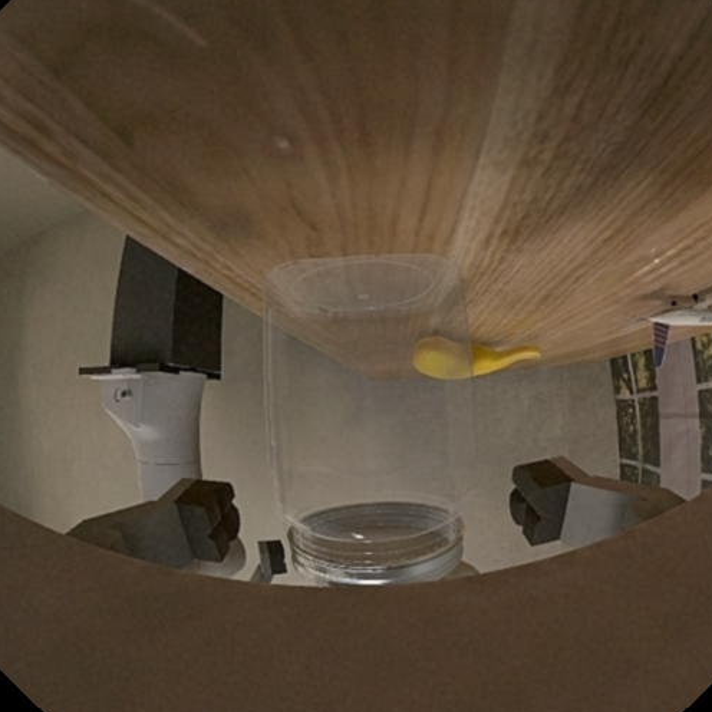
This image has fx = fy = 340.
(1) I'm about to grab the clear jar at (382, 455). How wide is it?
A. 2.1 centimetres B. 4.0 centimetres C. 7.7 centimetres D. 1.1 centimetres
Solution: C
